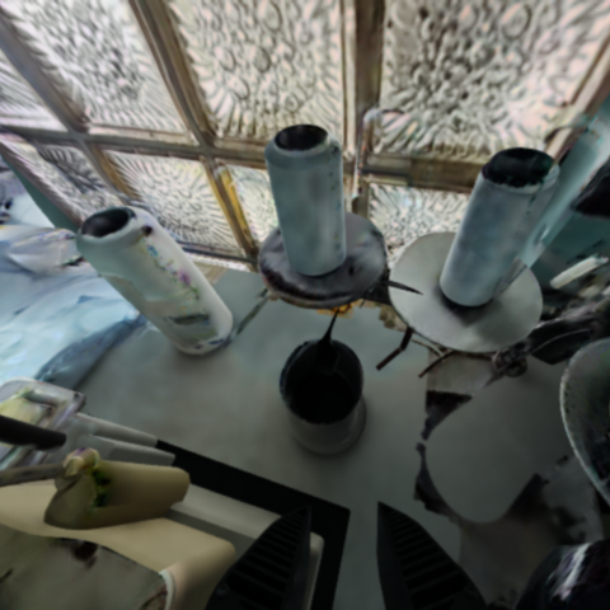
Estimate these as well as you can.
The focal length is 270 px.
In the gripper's forward direction, the gap from the tips to the dark container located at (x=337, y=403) measures 17.8 cm.
In the gripper's forward direction, the gap from the tips to the white thread cone located at (x=149, y=249) measures 9.0 cm.
In the gripper's forward direction, the gap from the tips to the surface at (x=581, y=460) measures 1.2 cm.
